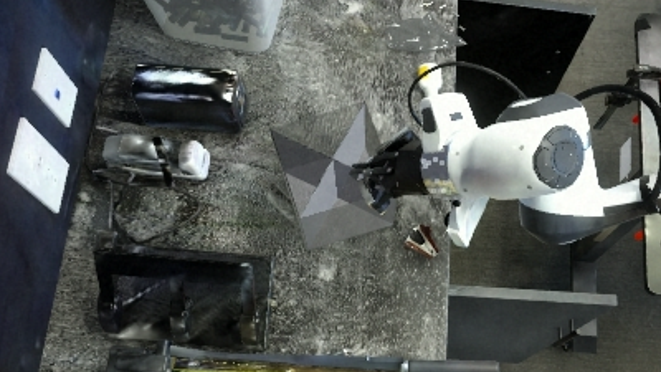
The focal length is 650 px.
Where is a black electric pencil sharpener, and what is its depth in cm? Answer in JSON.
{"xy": [156, 95], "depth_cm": 104.2}
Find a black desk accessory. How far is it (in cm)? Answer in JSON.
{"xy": [209, 310], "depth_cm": 102.4}
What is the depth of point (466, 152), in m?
0.748
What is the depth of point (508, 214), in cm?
203.5
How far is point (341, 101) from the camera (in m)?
1.157
